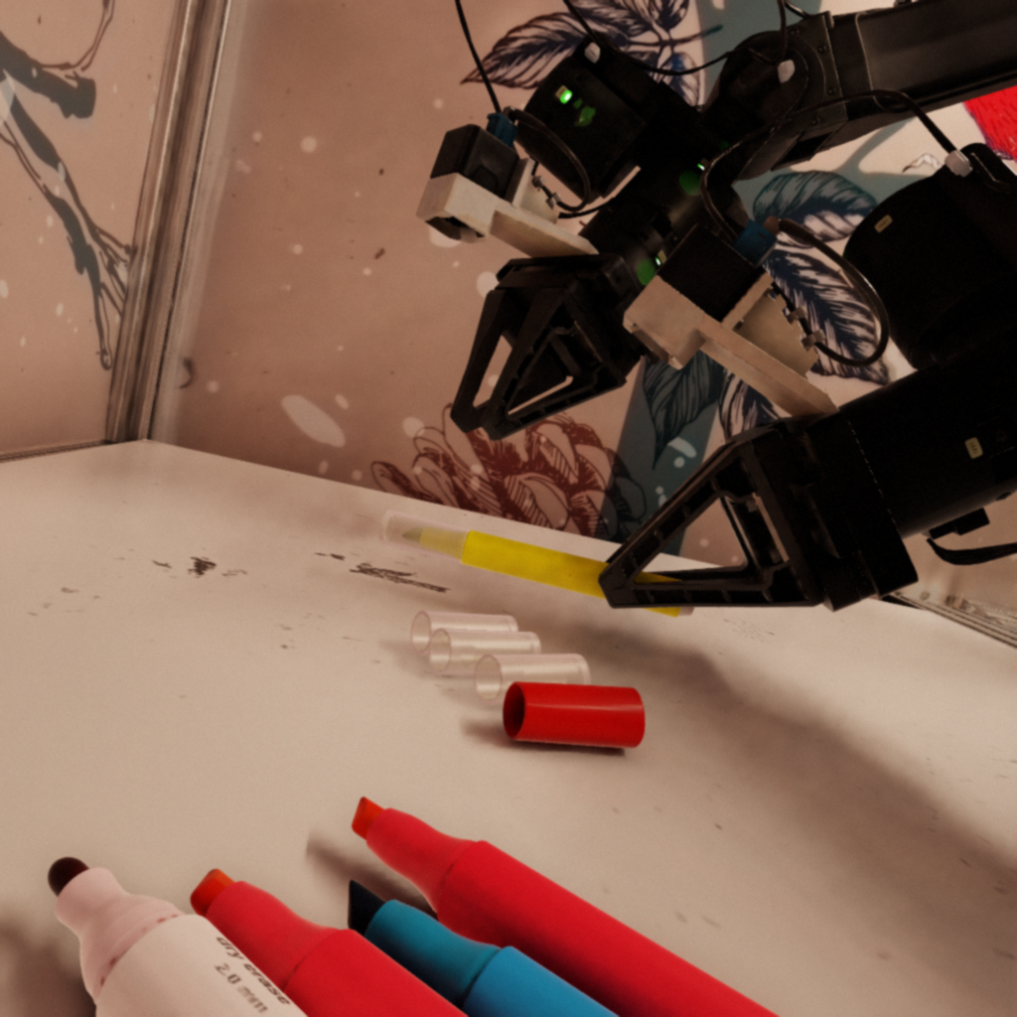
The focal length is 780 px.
Give the true size of the red pen cap at (536, 702) along its longest axis. In metres, please. Round it. Just the number.
0.04
Of the yellow pen at (540, 562) and the red pen cap at (536, 702), which has the smaller depth?
red pen cap
